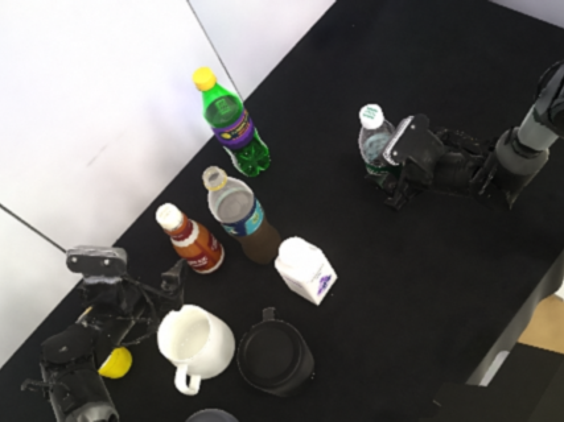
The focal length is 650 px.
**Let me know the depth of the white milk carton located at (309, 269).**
0.890 m

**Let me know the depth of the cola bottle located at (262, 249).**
0.981 m

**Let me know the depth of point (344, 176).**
1.061 m

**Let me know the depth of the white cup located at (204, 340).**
0.962 m

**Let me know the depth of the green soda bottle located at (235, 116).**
0.967 m

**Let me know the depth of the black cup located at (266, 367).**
0.855 m

